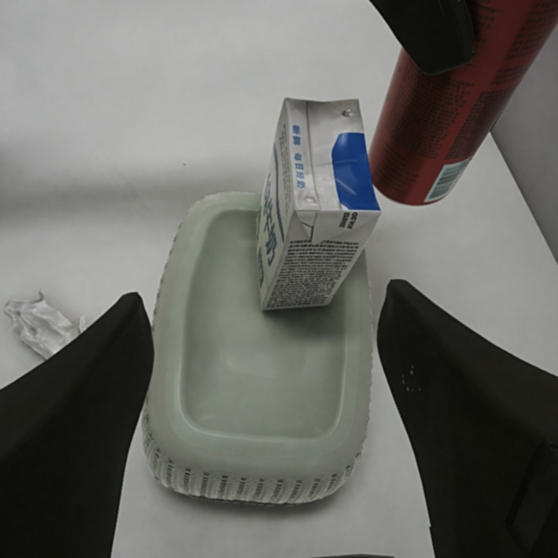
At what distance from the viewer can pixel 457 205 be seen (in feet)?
1.41

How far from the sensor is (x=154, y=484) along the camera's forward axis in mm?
323

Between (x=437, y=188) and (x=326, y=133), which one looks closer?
(x=326, y=133)

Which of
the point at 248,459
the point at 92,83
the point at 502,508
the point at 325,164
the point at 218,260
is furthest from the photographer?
the point at 92,83

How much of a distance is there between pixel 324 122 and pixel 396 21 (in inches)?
1.87

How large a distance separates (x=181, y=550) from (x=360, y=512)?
0.415ft

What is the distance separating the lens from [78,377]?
0.260 ft

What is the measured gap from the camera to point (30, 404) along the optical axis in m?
0.07

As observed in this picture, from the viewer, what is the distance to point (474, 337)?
88 mm

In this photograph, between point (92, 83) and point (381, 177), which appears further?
point (92, 83)

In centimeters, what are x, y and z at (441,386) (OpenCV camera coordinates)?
(3.1, 2.0, 8.4)

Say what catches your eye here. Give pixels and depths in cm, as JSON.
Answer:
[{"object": "crumpled white tissue", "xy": [43, 329], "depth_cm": 34.6}]

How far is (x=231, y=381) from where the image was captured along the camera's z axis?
251 millimetres

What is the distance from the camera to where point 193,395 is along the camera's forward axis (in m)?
0.25

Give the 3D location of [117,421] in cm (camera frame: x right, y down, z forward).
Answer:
(-3.5, 3.1, 9.7)

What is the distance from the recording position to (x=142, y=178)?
17.36 inches

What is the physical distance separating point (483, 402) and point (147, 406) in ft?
0.70

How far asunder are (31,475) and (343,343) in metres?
0.22
